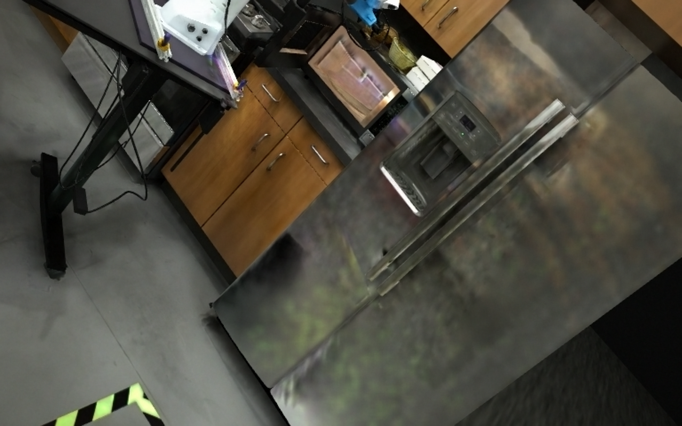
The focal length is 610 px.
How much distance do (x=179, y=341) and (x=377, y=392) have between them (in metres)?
0.773

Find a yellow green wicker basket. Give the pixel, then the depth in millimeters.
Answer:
(407,60), 2594 millimeters

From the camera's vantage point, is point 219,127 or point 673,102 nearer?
point 673,102

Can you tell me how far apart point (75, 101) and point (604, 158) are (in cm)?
236.7

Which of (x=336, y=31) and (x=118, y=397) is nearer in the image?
(x=118, y=397)

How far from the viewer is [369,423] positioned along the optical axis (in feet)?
6.981

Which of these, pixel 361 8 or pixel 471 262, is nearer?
pixel 471 262

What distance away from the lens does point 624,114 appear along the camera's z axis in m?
1.765

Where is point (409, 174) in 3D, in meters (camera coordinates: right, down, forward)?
(0.239, -0.134, 2.131)

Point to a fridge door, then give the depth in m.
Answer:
[626,159], 1.760 m

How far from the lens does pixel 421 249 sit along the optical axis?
196.8cm

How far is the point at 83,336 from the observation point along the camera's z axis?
79.03 inches

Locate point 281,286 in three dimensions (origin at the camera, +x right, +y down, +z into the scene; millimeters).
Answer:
(-223, 272, 2280)

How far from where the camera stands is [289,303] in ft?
7.431

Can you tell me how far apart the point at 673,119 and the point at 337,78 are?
1.476 metres

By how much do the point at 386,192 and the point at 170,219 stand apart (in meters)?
1.193

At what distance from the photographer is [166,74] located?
1.711m

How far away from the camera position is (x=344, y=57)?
2845mm

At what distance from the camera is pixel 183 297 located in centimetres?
250.0
